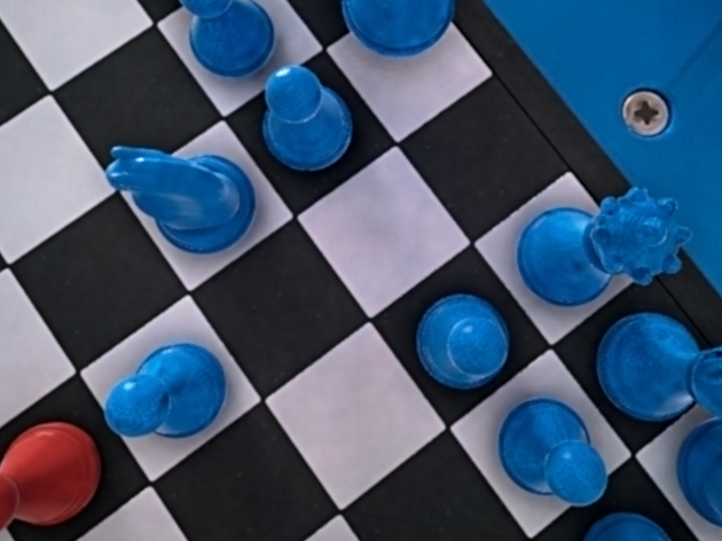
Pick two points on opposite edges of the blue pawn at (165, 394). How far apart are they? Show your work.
True size ≈ 1.4 cm
Edge pixels: (139, 366), (200, 431)
Size in the image = √((200 − 139)² + (431 − 366)²) = 89 px
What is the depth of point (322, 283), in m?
0.104
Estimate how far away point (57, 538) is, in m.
0.098
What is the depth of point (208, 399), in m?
0.096
